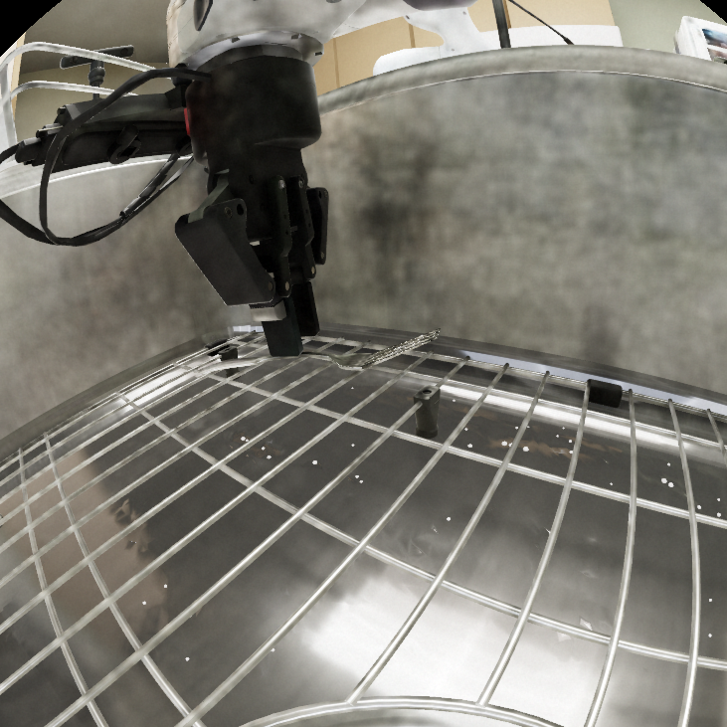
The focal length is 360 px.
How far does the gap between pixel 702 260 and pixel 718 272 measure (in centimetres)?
1.2

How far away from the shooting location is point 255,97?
0.135 metres

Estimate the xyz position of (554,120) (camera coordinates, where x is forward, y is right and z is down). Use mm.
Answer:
(159, 109, -150)

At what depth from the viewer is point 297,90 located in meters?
0.144

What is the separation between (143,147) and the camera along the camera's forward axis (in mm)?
176

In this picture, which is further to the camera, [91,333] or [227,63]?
[91,333]

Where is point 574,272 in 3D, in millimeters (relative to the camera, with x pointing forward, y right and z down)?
(180, 122, -57)

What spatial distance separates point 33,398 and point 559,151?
0.408 meters

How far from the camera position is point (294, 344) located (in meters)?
0.214

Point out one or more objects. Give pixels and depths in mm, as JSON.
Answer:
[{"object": "sink bottom grid", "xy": [427, 399], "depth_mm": 177}, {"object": "small utensil", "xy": [360, 364], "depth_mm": 215}]

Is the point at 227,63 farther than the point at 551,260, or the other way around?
the point at 551,260

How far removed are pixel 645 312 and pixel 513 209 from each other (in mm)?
100

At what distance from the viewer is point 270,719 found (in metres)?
0.051

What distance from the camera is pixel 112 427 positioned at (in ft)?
0.628

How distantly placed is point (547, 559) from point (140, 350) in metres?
0.332

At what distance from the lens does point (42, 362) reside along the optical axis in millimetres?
207

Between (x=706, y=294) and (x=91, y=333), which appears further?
(x=91, y=333)

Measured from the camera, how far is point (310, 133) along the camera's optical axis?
0.534 ft
